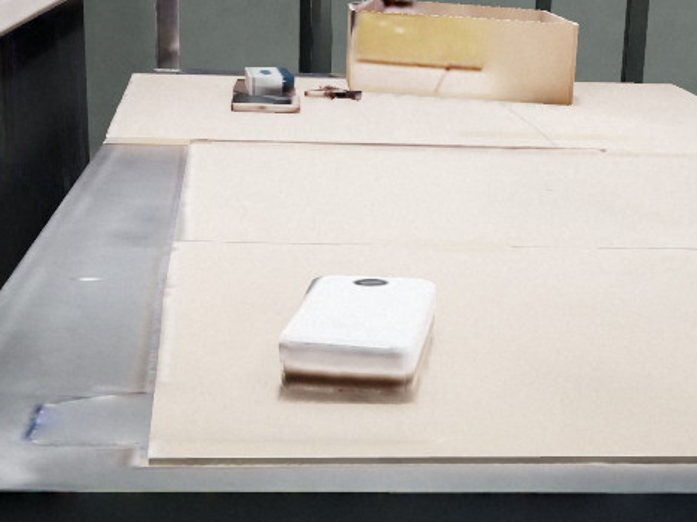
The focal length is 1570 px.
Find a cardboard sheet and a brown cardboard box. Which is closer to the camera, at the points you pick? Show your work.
Cardboard sheet: pixel (406, 121), depth ≈ 171.4 cm
Brown cardboard box: pixel (470, 60), depth ≈ 190.8 cm
Depths: 171.4 < 190.8
Closer to the camera: cardboard sheet
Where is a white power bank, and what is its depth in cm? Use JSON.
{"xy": [391, 321], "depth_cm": 82.6}
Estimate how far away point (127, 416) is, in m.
0.753
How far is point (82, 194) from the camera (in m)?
1.272
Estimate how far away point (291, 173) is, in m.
1.393
